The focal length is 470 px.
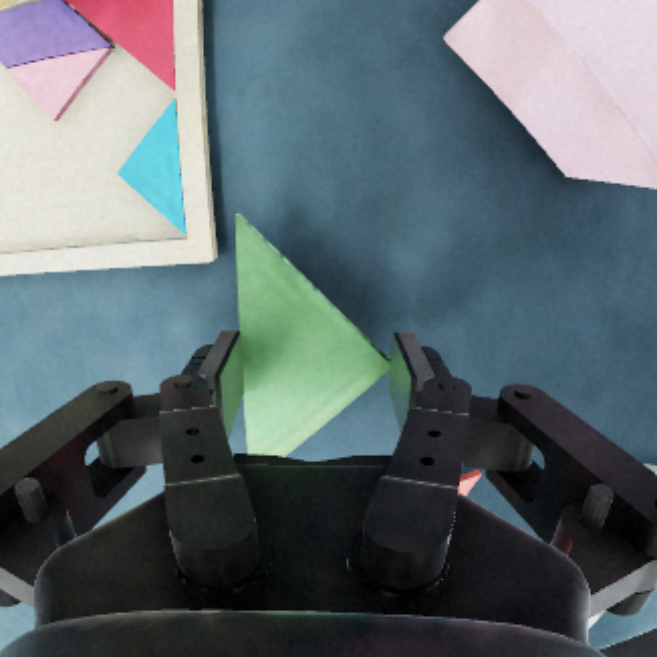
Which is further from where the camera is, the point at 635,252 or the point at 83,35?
the point at 635,252

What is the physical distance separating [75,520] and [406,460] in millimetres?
71

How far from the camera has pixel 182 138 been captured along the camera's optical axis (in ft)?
0.483

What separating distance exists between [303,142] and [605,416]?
0.597ft

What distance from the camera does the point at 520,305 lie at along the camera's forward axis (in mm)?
177

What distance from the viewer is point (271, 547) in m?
0.065

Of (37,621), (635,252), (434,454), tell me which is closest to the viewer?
(37,621)

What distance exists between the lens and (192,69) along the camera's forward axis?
0.456ft

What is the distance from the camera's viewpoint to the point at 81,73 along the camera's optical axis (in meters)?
0.137

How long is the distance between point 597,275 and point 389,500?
0.155m

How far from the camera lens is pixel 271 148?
0.156m

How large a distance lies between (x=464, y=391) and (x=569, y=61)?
8.5 cm

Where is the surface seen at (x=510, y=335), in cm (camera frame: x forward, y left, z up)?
(18.1, -7.3, -0.4)

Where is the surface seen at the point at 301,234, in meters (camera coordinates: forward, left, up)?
(0.167, 0.010, 0.034)

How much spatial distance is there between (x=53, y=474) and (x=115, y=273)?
10.9 centimetres

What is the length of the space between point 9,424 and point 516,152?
261 millimetres

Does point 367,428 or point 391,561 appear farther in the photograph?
point 367,428

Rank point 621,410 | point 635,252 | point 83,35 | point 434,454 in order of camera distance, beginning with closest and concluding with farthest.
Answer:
1. point 434,454
2. point 83,35
3. point 635,252
4. point 621,410

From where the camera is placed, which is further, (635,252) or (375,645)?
(635,252)

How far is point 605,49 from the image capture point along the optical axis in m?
0.085

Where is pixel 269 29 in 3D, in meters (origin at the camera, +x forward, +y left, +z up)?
(0.141, 0.021, 0.104)

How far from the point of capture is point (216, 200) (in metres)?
0.162

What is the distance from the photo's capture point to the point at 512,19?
9.5 centimetres
